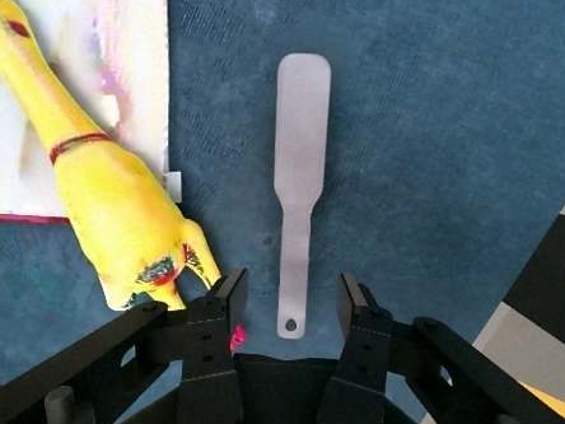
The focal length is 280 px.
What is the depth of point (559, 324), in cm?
31.6
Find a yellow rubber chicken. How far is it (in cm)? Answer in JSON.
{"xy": [97, 194], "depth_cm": 18.3}
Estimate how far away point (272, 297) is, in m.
0.258
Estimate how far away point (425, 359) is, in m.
0.098
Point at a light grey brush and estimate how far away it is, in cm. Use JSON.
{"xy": [303, 145], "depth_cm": 20.2}
